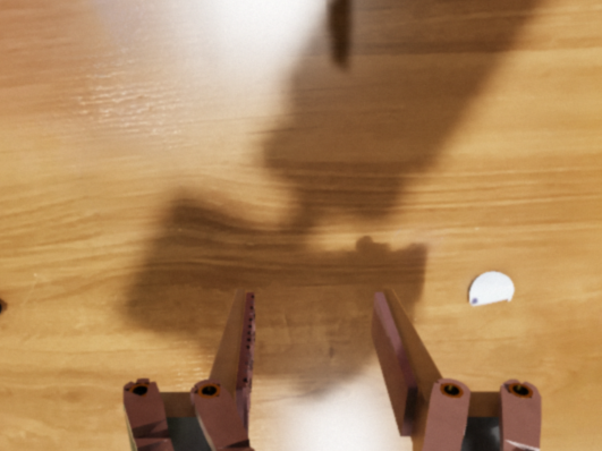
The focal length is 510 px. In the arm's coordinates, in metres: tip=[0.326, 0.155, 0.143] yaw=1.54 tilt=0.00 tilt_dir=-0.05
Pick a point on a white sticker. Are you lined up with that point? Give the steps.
White sticker: pixel (489, 287)
Spot straight below the gripper: (305, 236)
Gap right in the picture ≈ 0.101 m
Gap up in the picture ≈ -0.028 m
Picture right, in the arm's axes = (cos(yaw), sin(yaw)) = (cos(1.54), sin(1.54)) = (0.031, 1.000)
Picture up, in the arm's axes = (-sin(yaw), cos(yaw)) = (-1.000, 0.031)
Move = gap right * picture right + gap up * picture up = 0.101 * (0.031, 1.000) + (-0.028) * (-1.000, 0.031) = (0.031, 0.100) m
Goal = tip + move = (0.326, 0.155) + (0.031, 0.100) = (0.357, 0.255) m
Length of the move = sqrt(0.031^2 + 0.100^2) = 0.105 m
Lined up (within 0.02 m)? 0.105 >= 0.02, so no
